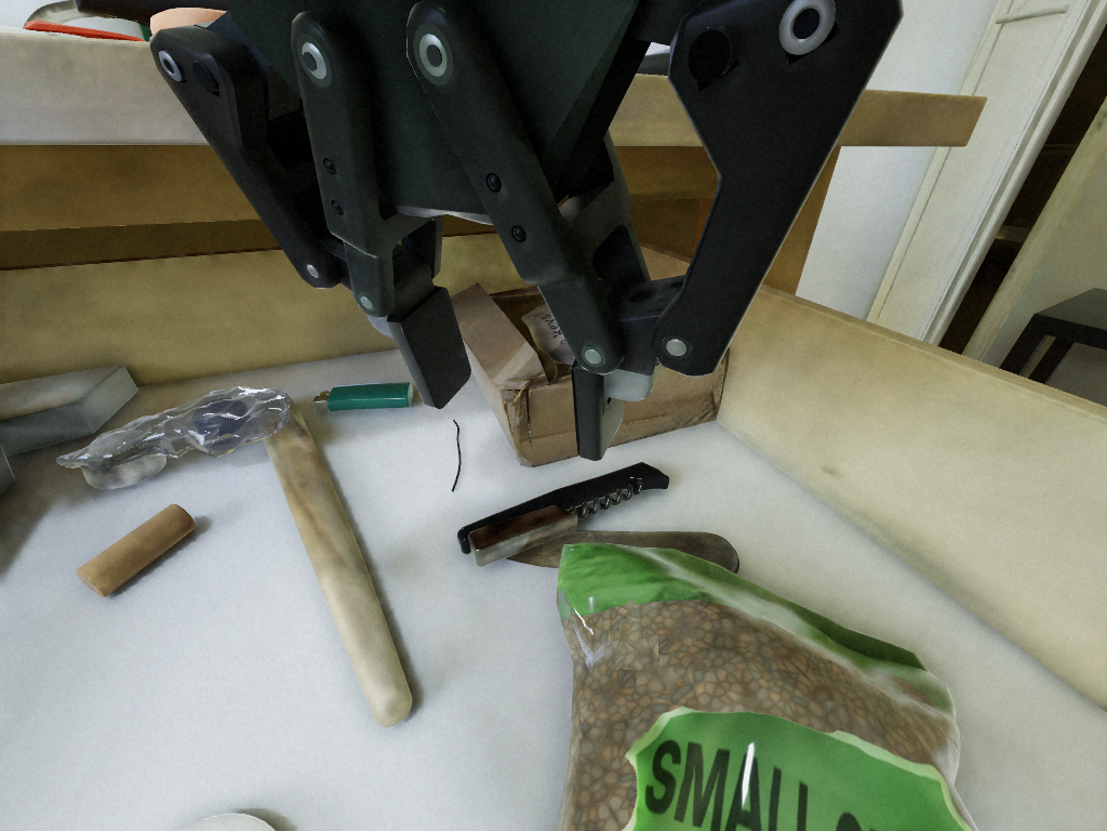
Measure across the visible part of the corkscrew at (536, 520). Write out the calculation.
True size: about 11.5 cm
Edges: (462, 551), (661, 471)
Size in pixels = sqrt((661 - 462)^2 + (551 - 471)^2) = 214 px
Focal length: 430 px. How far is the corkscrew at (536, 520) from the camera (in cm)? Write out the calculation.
Depth = focal length * true size / size in pixels = 430 * 11.5 / 214 = 23.1 cm
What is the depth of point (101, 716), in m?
0.149
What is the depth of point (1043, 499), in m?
0.156
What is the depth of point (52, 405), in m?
0.276
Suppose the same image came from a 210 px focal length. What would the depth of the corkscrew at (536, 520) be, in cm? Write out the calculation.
Depth = focal length * true size / size in pixels = 210 * 11.5 / 214 = 11.3 cm
